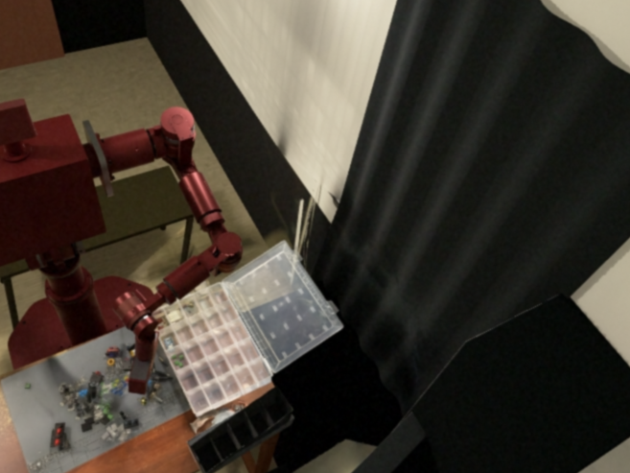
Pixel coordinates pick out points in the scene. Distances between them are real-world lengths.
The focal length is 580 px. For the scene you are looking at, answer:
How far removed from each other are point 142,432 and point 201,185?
0.675 metres

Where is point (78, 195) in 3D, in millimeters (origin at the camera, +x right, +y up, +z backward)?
(-585, 102, -1410)

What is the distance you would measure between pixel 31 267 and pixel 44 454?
48.9 centimetres

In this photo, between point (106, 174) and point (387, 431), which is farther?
point (387, 431)

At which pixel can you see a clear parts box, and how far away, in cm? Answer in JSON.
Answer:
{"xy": [258, 297], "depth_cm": 175.7}

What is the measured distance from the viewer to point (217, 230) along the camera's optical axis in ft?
4.985

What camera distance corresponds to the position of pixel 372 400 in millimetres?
2037

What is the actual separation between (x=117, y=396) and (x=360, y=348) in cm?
89.9

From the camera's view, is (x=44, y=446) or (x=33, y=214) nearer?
(x=33, y=214)

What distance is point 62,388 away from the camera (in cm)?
157.4

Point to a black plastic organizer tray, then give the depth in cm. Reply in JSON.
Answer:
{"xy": [244, 432], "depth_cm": 158.2}

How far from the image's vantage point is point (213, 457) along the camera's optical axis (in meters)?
1.534

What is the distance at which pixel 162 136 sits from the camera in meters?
1.484

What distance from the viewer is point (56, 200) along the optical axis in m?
1.386

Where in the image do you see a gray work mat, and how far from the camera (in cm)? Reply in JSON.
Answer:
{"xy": [81, 361], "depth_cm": 162.9}

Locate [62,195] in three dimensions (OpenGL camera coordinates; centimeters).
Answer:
(-61.2, 10.0, -138.5)

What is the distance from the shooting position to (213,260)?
1.423m

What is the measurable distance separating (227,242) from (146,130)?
37.8 centimetres

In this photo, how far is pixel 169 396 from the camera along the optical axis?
1.610 metres
